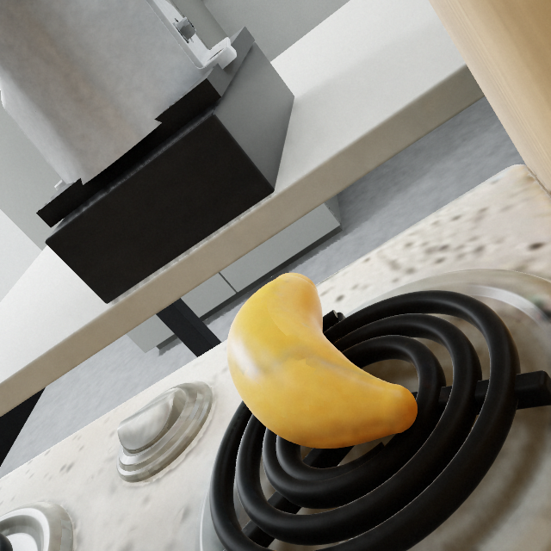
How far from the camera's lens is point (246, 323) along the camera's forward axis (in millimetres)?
183

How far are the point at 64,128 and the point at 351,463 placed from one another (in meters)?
0.369

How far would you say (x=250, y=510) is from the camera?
0.552 feet

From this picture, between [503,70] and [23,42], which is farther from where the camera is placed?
[23,42]

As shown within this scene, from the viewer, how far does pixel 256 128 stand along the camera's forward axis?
476 millimetres

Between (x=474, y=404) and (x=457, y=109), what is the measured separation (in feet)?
0.959

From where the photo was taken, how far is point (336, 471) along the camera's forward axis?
0.158 m

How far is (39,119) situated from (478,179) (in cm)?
163.2

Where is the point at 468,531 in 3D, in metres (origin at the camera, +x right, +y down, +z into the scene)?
(0.041, 0.055, 0.138)

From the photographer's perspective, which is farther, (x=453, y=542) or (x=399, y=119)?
(x=399, y=119)

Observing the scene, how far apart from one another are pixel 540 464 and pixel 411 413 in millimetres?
29

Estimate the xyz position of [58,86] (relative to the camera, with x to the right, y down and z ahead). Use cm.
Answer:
(-14.7, -12.8, 43.6)

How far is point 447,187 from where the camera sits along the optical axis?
6.509 feet

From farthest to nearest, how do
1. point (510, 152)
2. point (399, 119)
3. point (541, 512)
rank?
1. point (510, 152)
2. point (399, 119)
3. point (541, 512)

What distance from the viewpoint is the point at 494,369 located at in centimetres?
15.0

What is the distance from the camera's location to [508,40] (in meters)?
0.114

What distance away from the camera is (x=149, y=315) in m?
0.488

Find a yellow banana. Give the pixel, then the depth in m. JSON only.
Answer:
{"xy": [284, 328], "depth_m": 0.173}
